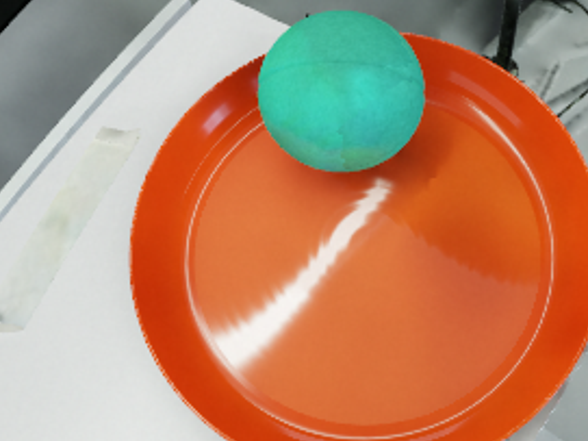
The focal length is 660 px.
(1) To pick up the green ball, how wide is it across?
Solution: 6.1 cm.
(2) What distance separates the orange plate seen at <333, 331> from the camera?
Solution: 24.7 cm.
